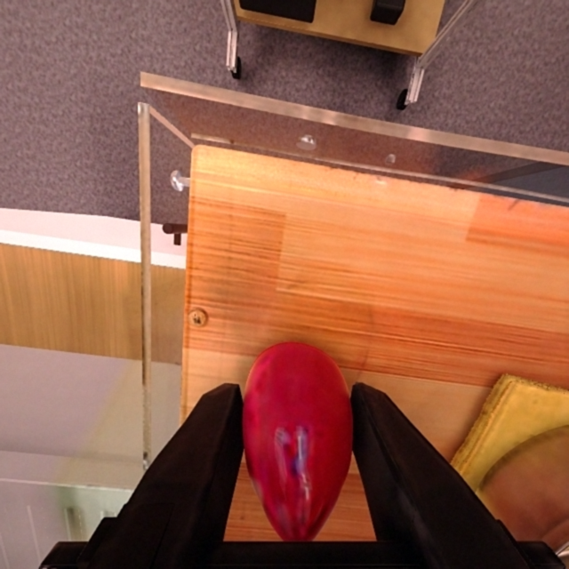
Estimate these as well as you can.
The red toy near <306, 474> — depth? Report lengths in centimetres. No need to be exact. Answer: 5 centimetres.
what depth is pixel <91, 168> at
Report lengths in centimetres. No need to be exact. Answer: 61 centimetres.
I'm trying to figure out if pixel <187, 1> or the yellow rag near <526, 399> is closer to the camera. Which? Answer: The yellow rag near <526, 399>.
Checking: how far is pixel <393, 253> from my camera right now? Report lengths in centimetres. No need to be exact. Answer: 8 centimetres.
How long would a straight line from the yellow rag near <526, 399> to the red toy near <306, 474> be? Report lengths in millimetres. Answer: 104 millimetres.
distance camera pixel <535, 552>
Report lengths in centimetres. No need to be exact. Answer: 4 centimetres.
